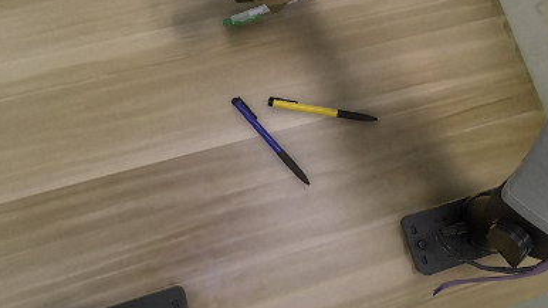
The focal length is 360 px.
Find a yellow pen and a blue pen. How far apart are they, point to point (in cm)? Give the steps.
Yellow pen: at (351, 114), depth: about 47.0 cm
Blue pen: at (264, 132), depth: about 45.5 cm
Gap across the image: about 11.4 cm
Depth gap = 47.0 - 45.5 = 1.5 cm
Straight-line distance = sqrt(gap across the image^2 + depth gap^2) = sqrt(11.4^2 + 1.5^2) = 11.5 cm
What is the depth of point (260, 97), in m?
0.477
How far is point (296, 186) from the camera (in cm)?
45.1
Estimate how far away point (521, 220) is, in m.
0.315
